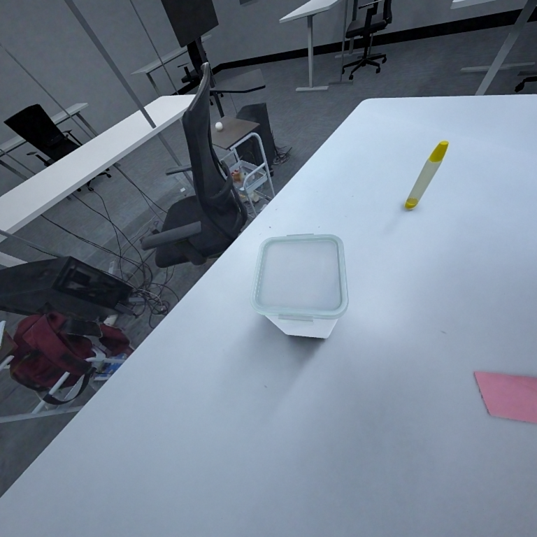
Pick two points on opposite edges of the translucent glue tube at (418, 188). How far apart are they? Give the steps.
True size ~ 10.4 cm
Endpoints: (407, 208), (433, 162)
Size in the image = sqrt((433 - 407)**2 + (208 - 162)**2) = 53 px
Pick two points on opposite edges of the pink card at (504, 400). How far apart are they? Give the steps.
True size ~ 5.4 cm
Endpoints: (503, 417), (507, 374)
Size in the image = sqrt((507 - 503)**2 + (417 - 374)**2) = 43 px
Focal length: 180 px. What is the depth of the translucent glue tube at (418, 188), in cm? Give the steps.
Distance from the camera = focal length * true size / size in the image = 180 * 10.4 / 53 = 35.3 cm
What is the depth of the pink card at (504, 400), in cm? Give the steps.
Distance from the camera = focal length * true size / size in the image = 180 * 5.4 / 43 = 22.6 cm
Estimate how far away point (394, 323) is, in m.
0.304
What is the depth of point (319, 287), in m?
0.183
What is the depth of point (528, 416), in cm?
21.9
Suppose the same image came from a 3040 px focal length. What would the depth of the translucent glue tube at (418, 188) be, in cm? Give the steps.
Distance from the camera = focal length * true size / size in the image = 3040 * 10.4 / 53 = 596.5 cm
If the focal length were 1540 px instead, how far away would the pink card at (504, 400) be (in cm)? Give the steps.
Distance from the camera = focal length * true size / size in the image = 1540 * 5.4 / 43 = 193.4 cm
